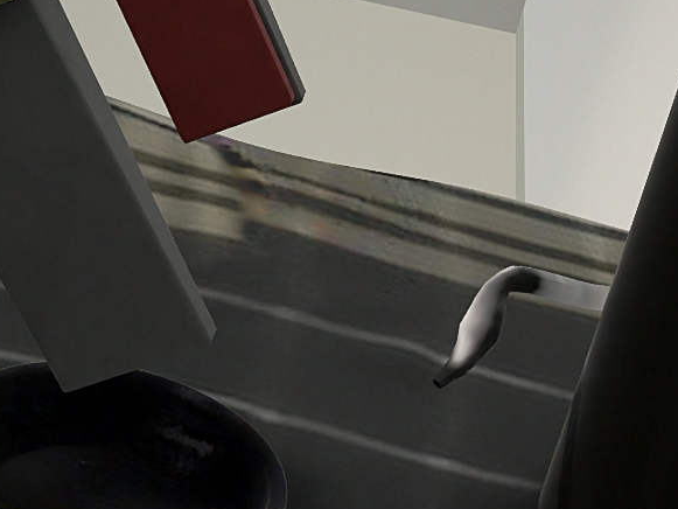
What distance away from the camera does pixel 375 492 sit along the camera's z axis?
0.420 meters

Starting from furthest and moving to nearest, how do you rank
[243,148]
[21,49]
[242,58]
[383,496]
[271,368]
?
[243,148], [271,368], [383,496], [242,58], [21,49]

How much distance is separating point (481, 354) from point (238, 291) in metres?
0.096

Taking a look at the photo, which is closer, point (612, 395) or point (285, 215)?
point (612, 395)

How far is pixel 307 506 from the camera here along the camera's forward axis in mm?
411

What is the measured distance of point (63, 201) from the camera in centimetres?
30.0

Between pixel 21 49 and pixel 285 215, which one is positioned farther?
pixel 285 215

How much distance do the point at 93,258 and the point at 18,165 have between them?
17 mm

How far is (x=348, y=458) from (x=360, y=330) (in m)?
0.053

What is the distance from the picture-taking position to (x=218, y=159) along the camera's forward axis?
1.726 ft

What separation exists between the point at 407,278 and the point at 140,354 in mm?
197

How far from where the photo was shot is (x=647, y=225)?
15.12 inches

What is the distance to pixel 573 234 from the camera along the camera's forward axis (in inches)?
21.34

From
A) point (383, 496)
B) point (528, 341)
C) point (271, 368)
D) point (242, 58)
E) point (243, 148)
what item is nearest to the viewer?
point (242, 58)

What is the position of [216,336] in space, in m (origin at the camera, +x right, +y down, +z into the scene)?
(-0.025, 0.017, 0.458)

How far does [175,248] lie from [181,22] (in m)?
0.087

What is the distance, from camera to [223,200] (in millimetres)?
510

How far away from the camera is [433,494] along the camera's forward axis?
0.424 m

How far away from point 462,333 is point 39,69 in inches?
4.91

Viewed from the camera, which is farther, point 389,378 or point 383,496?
point 389,378

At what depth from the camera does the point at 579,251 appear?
1.757 feet

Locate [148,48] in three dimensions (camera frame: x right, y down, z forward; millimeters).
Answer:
(-33, -36, 388)

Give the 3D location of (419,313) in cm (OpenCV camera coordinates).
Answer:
(1.8, 1.3, 49.0)
